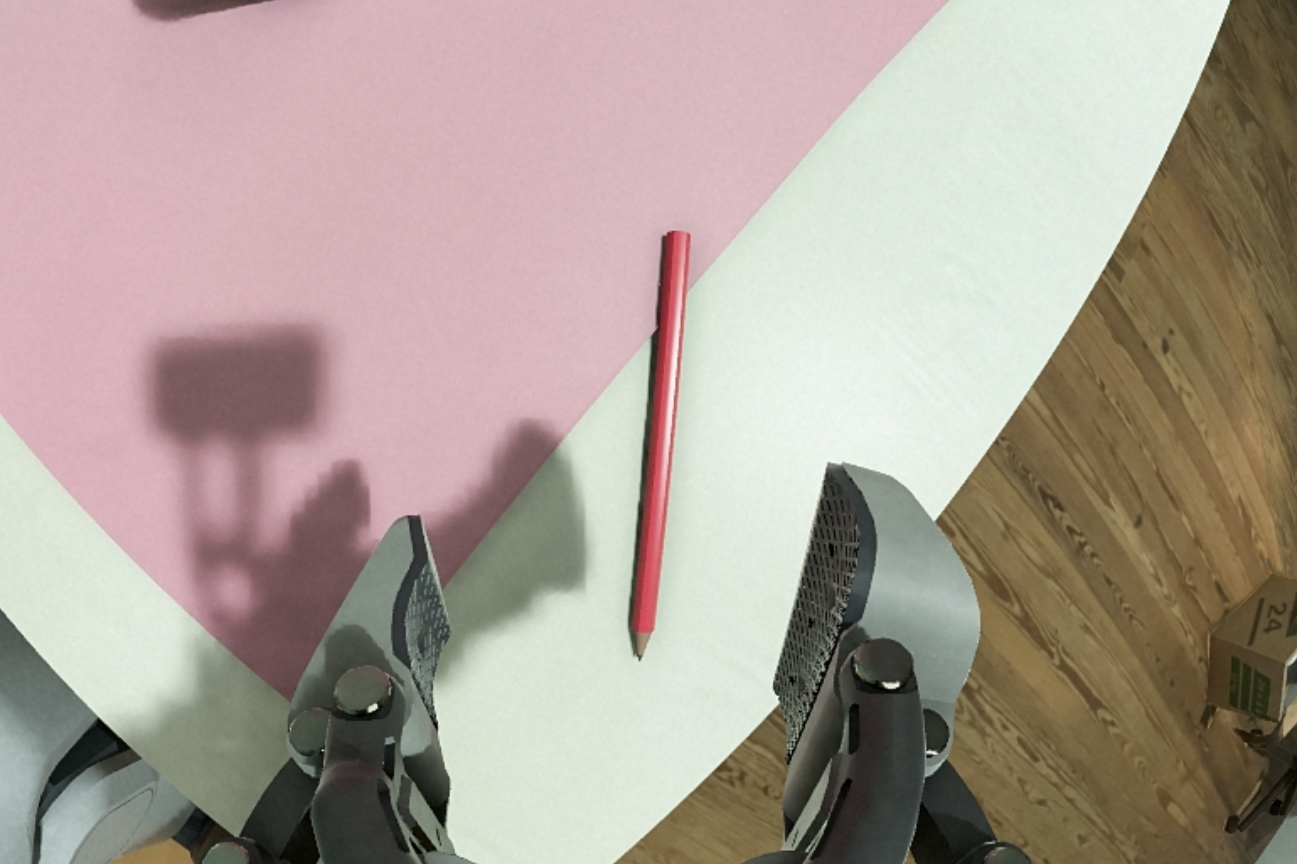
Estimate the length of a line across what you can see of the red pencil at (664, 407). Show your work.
Physical span ≈ 15.4 cm
Opposite edges: (642, 656), (680, 231)
Span in the image = √((680 - 642)² + (656 - 231)²) = 427 px
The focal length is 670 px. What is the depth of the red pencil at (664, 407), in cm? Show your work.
Depth = focal length · physical span / span in the image = 670 · 15.4 / 427 = 24.2 cm
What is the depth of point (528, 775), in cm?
25.5
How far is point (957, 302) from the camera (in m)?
0.234
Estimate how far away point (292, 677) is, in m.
0.245
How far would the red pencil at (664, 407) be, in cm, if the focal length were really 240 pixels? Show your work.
Depth = focal length · physical span / span in the image = 240 · 15.4 / 427 = 8.7 cm
